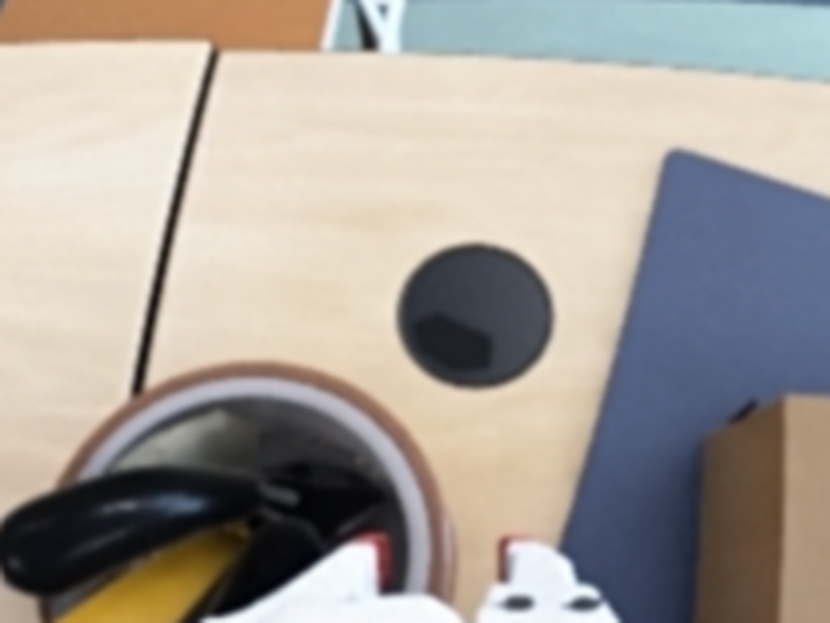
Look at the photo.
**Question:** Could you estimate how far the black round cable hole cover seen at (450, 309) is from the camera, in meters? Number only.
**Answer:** 0.29

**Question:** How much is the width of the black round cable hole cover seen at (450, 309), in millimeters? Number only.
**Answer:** 55

